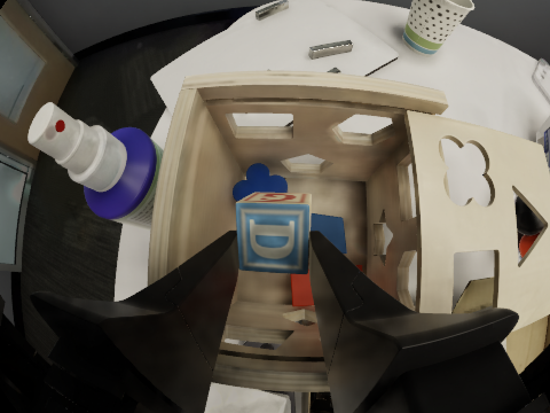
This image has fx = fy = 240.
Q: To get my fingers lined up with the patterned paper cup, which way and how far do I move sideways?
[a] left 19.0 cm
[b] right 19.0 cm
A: b
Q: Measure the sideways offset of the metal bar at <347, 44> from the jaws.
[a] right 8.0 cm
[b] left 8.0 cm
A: a
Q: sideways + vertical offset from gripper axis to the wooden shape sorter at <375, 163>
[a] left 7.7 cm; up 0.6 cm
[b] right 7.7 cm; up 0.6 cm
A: b
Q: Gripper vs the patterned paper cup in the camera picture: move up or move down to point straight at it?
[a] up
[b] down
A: a
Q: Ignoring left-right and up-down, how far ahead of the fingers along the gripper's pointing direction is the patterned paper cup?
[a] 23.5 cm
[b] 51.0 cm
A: a
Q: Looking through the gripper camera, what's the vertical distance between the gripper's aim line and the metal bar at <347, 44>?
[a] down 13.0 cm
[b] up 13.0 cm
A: b
